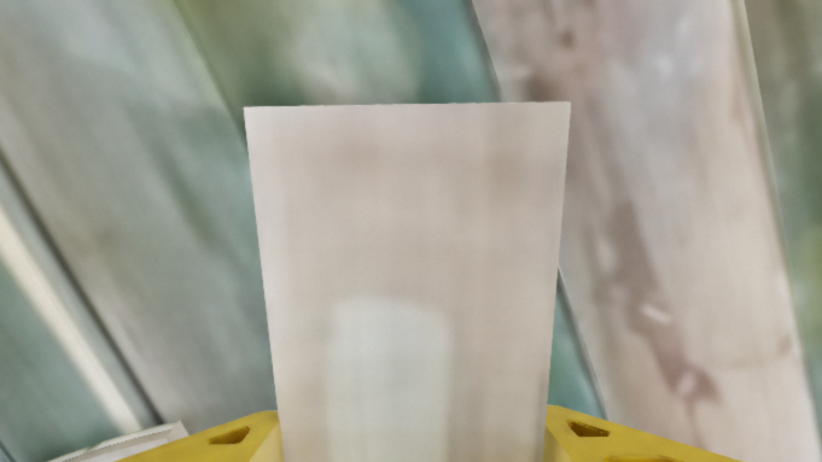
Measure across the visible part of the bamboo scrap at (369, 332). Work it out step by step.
Real span ≈ 4.4 cm
Endpoints: (269, 334), (552, 329)
Apparent span = √((552 − 269)² + (334 − 329)²) = 283 px
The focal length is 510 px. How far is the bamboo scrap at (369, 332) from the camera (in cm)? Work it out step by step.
Depth = focal length × real span ÷ apparent span = 510 × 4.4 ÷ 283 = 7.9 cm
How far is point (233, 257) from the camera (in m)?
0.111
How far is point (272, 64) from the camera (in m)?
0.100
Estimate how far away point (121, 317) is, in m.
0.116
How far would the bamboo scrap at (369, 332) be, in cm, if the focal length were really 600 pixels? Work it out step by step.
Depth = focal length × real span ÷ apparent span = 600 × 4.4 ÷ 283 = 9.3 cm
